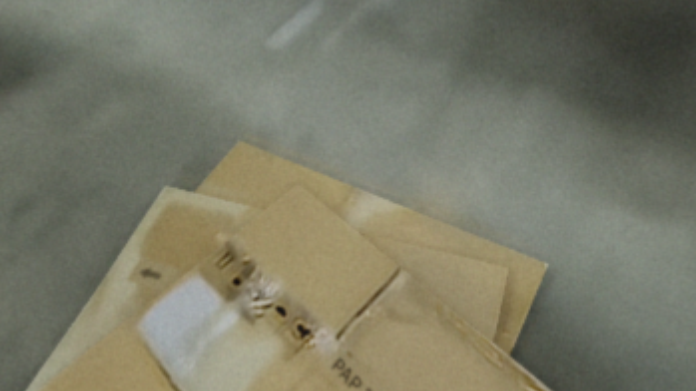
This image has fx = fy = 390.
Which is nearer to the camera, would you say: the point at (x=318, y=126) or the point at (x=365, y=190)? the point at (x=365, y=190)
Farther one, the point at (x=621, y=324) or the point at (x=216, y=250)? the point at (x=216, y=250)
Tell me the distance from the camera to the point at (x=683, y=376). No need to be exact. 35 centimetres
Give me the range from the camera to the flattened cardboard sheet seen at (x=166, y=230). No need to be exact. 63 centimetres
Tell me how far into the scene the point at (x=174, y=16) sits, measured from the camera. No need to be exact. 97 centimetres
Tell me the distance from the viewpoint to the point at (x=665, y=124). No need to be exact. 53 centimetres
